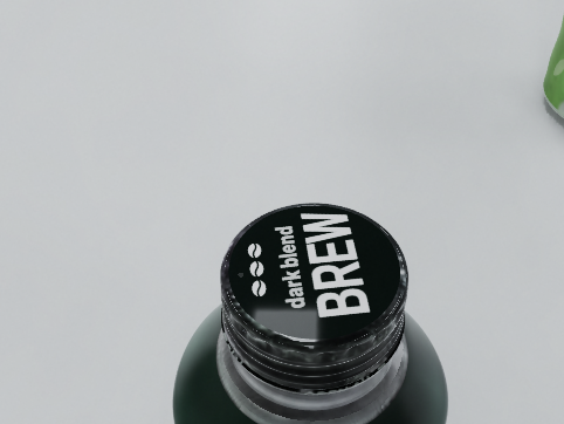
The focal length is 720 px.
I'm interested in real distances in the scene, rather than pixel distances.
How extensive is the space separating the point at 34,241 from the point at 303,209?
20.8 cm

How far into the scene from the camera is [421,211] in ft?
1.088

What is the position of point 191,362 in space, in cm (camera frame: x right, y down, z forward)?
(-2.1, 3.6, 17.0)

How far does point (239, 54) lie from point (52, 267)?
174 millimetres

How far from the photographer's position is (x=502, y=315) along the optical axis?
29.0 centimetres

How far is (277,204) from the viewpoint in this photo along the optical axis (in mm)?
337

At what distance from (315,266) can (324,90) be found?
26.8 cm

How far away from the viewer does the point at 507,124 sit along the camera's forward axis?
1.224ft

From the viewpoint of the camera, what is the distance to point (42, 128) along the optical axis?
37.9 cm

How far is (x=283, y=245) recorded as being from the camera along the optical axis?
0.144m

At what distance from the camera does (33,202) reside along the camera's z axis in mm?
342

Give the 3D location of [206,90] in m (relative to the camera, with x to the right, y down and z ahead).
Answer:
(-0.041, -0.066, 0.398)

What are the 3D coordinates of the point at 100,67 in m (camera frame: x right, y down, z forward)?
(-0.102, -0.081, 0.415)

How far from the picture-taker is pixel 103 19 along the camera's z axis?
449mm

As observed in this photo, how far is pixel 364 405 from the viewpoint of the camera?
0.147m

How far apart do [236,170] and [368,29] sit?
14.3cm

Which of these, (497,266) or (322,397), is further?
(497,266)

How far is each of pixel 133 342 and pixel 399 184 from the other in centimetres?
14.5

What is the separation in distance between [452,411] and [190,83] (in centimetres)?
23.2
